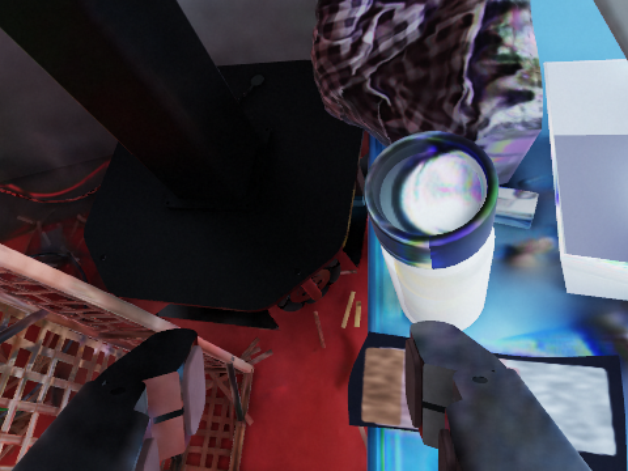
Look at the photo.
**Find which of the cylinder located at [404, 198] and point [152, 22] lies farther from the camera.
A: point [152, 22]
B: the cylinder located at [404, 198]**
A: point [152, 22]

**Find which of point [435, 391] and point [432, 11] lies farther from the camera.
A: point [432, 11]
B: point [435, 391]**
A: point [432, 11]

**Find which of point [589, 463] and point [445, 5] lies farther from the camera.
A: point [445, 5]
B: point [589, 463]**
A: point [445, 5]

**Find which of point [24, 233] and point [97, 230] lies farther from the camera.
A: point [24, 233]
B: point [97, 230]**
A: point [24, 233]

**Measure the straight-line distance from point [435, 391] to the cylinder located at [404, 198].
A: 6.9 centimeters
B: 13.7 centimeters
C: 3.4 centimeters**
B: 13.7 centimeters

